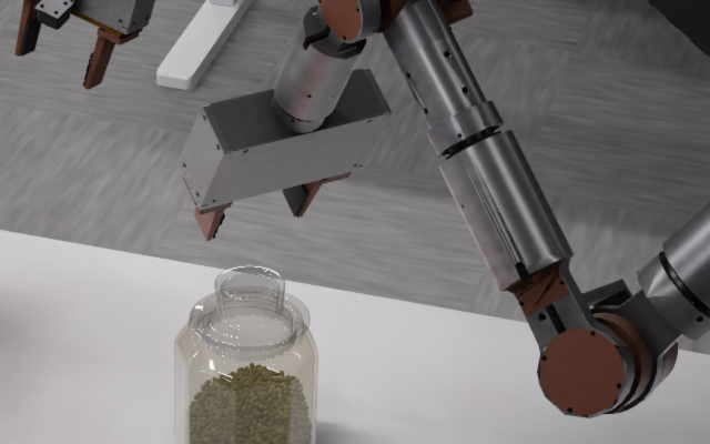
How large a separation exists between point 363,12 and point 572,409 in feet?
1.02

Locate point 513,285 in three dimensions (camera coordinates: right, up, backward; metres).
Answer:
(0.111, -0.045, -1.690)

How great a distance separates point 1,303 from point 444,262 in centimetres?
155.4

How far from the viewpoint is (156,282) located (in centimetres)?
231.3

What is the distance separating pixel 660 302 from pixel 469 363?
549 mm

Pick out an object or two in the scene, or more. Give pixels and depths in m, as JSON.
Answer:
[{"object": "clear jar lid", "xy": [261, 299], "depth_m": 1.950}]

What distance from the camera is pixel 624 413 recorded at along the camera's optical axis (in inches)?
85.11

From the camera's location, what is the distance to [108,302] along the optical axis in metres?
2.28

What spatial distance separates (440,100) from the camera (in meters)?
1.69

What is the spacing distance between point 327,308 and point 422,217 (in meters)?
1.59

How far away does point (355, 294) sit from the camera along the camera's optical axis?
2307 millimetres

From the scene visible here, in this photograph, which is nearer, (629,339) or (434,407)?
(629,339)

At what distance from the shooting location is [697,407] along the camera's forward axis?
2173mm

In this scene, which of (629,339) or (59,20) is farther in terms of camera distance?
(59,20)

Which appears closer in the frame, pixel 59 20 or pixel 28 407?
pixel 28 407

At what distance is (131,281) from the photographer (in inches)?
91.06

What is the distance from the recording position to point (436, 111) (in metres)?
1.69

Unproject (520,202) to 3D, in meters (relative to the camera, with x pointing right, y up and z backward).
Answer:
(0.115, 0.013, -1.671)
